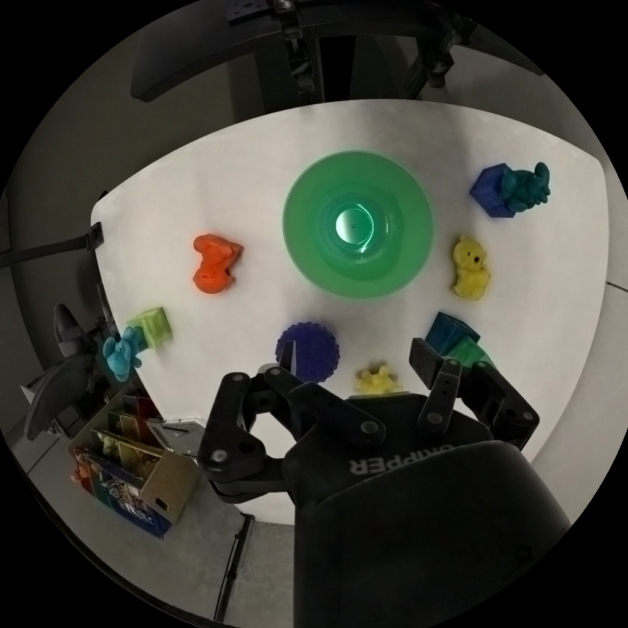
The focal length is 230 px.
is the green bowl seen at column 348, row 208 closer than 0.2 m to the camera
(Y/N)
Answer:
N
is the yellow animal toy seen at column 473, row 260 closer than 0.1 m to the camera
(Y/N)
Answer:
N
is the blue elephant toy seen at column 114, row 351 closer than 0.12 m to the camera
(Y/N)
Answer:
N
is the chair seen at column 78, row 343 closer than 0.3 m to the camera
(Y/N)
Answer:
N
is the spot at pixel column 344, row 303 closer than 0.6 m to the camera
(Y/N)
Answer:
Y
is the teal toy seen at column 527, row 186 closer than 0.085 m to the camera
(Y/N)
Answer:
N
